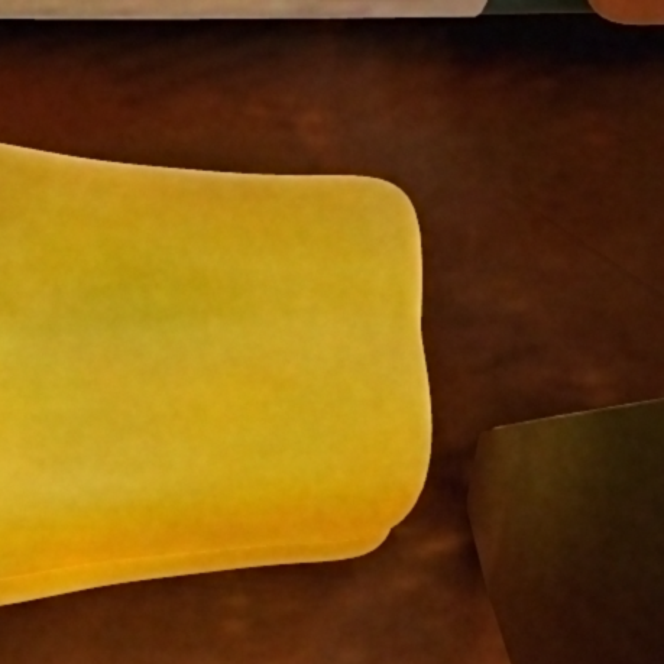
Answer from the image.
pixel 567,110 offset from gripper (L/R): right by 52 mm
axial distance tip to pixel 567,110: 39 mm
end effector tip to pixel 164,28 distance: 58 mm
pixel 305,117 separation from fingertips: 49 mm
